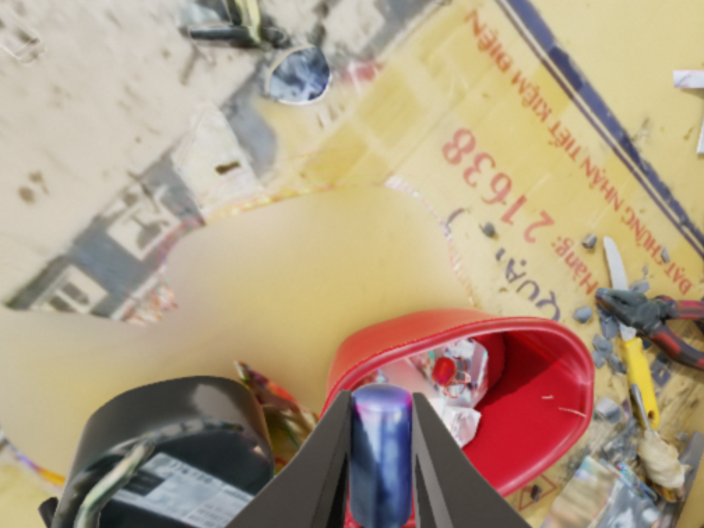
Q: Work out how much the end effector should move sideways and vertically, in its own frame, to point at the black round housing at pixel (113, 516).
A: Shift 146 mm to the left and 131 mm down.
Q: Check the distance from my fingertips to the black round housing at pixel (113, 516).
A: 201 mm in a straight line.
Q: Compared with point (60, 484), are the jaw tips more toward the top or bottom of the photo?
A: The jaw tips are closer to the top edge than point (60, 484).
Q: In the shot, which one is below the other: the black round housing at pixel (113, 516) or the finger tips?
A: In the shot, the black round housing at pixel (113, 516) is below the finger tips.
